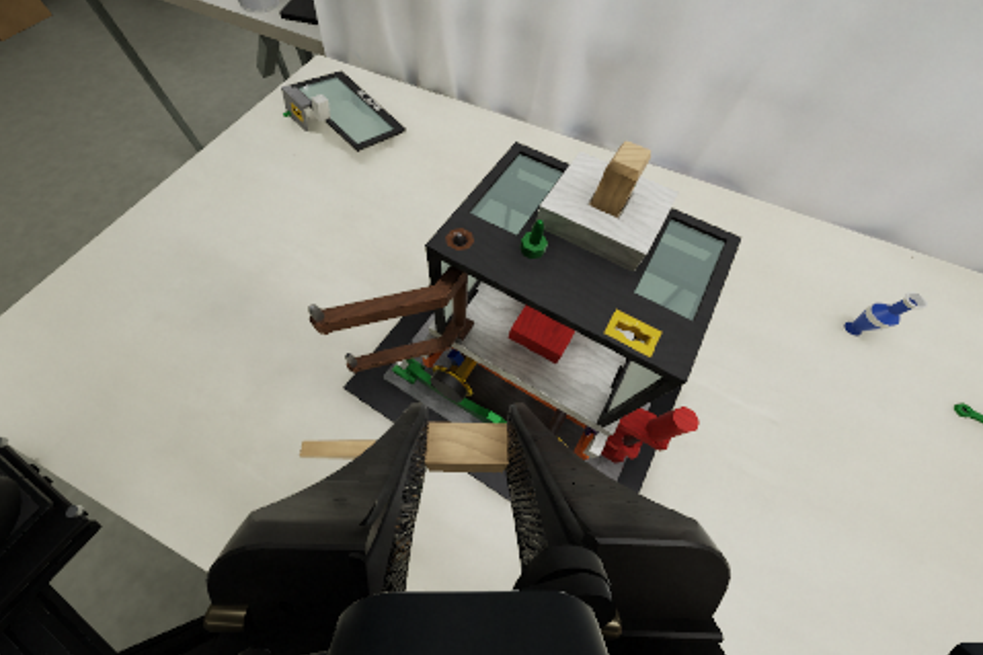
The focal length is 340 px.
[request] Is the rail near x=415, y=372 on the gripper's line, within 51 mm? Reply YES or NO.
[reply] NO.
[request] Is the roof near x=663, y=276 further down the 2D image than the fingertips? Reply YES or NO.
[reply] NO.
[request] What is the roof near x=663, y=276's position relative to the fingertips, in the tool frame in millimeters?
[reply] right 107, up 39, forward 84
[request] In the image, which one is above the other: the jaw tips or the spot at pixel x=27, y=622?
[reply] The jaw tips.
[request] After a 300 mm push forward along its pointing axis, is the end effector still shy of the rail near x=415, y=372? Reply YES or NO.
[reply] NO.
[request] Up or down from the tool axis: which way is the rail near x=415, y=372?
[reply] down
